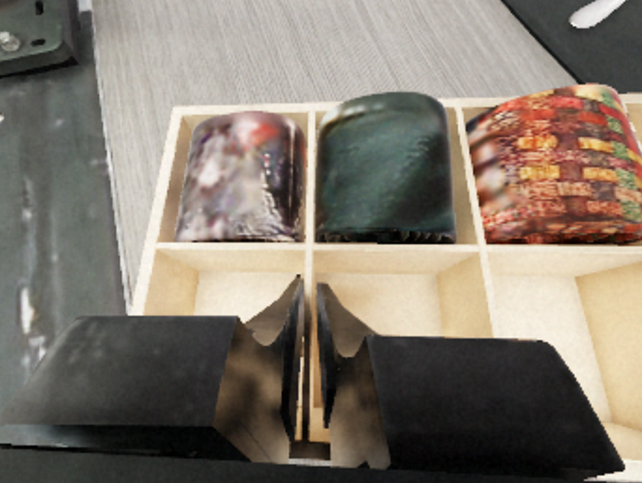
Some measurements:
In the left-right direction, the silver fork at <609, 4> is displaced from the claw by 0.26 metres right.
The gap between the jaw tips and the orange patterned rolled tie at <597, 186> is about 0.12 metres.
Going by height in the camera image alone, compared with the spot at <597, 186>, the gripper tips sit lower.
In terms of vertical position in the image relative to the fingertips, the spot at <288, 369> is further down.
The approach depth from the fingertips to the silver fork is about 0.24 metres.
